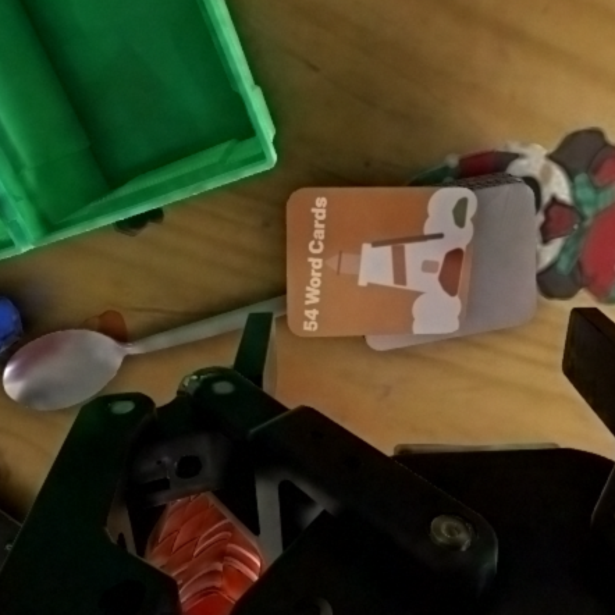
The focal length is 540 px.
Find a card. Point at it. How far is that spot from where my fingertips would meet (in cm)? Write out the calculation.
Where the fingertips would meet: pixel (415, 322), depth ≈ 17.1 cm
Card: pixel (406, 233), depth ≈ 20.2 cm
Forward = object depth − fingertip depth = 20.2 − 17.1 = 3.1 cm
Right of the fingertips ≈ 0.1 cm
Down from the fingertips ≈ -3.2 cm
Total distance = √(forward² + right² + down²) = √(3.1² + 0.1² + (-3.2)²) = 4.5 cm
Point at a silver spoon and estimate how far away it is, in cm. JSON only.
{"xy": [41, 379], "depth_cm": 24.2}
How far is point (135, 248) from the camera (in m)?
0.231
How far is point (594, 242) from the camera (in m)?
0.236
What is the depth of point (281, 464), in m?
0.088
